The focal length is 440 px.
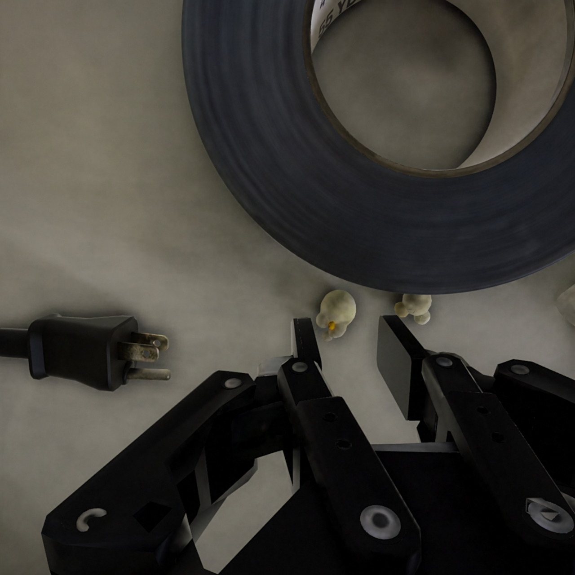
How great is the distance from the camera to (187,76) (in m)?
0.130

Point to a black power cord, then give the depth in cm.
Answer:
(77, 357), 17.2 cm

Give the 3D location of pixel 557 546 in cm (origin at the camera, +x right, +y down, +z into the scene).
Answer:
(3.8, 3.7, 6.3)

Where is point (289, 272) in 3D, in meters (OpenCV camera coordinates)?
(0.001, -0.007, 0.193)

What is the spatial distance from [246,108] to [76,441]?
0.166 m

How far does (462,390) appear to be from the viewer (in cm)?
11.0

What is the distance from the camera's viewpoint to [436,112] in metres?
0.185

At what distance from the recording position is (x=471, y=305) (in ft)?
0.647

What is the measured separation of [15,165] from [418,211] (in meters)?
0.163

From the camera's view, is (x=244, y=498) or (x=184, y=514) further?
(x=244, y=498)

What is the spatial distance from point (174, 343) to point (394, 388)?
9.8 cm

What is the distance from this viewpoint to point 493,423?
0.091m

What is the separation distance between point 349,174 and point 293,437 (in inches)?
3.03

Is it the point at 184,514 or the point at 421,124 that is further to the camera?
the point at 421,124

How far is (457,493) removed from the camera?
8.2cm

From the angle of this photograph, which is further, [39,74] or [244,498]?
[244,498]

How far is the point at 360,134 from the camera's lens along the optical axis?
186 millimetres

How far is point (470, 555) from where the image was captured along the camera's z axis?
0.226 ft
